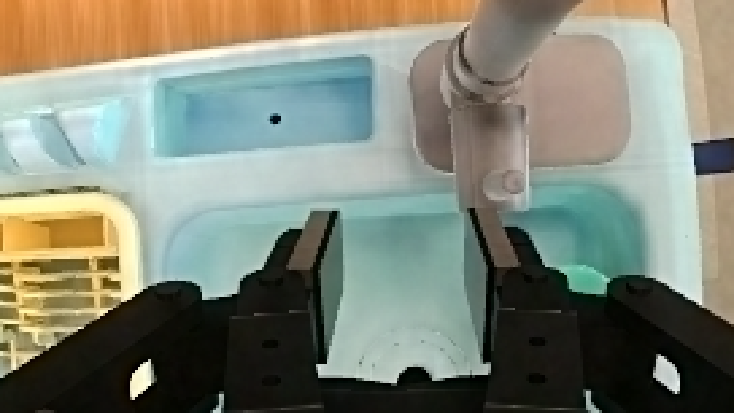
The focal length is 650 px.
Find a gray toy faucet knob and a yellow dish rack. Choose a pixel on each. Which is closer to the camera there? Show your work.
Gray toy faucet knob: at (492, 184), depth ~ 19.0 cm
Yellow dish rack: at (68, 233), depth ~ 29.9 cm
Depths: 19.0 < 29.9
Closer to the camera: gray toy faucet knob
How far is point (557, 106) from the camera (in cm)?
24.7
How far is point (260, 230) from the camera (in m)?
0.31
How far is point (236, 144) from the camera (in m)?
0.30
